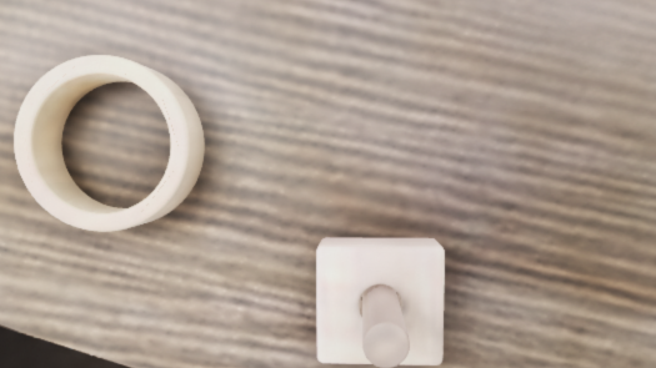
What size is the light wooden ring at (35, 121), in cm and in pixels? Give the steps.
Physical size ≈ 4.2 cm
Opposite edges: (17, 115), (198, 175)
Size in pixels = √((198 - 17)² + (175 - 115)²) = 191 px
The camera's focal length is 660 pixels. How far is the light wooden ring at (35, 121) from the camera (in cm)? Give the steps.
Depth = focal length × physical size / size in pixels = 660 × 4.2 / 191 = 14.5 cm
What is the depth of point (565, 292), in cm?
17.0
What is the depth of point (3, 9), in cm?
16.4
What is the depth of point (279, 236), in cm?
16.9
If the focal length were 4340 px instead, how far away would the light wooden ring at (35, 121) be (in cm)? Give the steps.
Depth = focal length × physical size / size in pixels = 4340 × 4.2 / 191 = 95.4 cm
